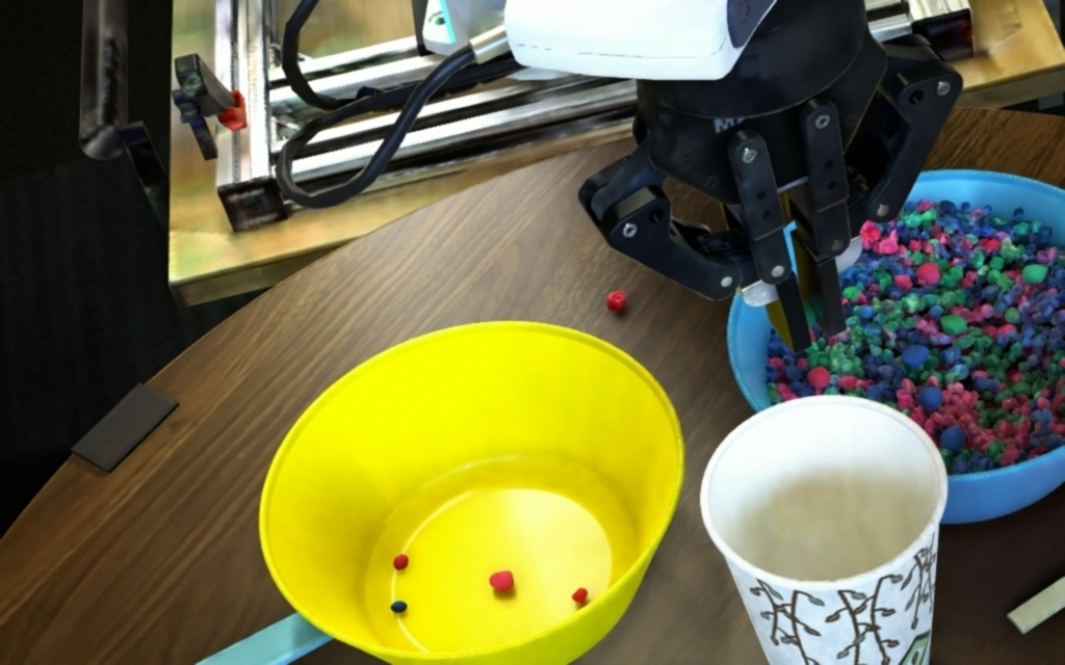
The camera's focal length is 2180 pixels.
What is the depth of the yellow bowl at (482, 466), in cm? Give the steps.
Real span ≈ 17.3 cm
Edge pixels: (262, 493), (681, 493)
Apparent span = 681 - 262 = 419 px
Distance from the camera = focal length * real span / apparent span = 2180 * 17.3 / 419 = 90.0 cm
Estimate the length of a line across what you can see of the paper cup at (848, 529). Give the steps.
Real span ≈ 8.1 cm
Edge pixels: (707, 529), (939, 529)
Apparent span = 939 - 707 = 232 px
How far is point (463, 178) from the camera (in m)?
1.449
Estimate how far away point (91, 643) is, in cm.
94.4
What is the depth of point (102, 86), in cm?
157.3
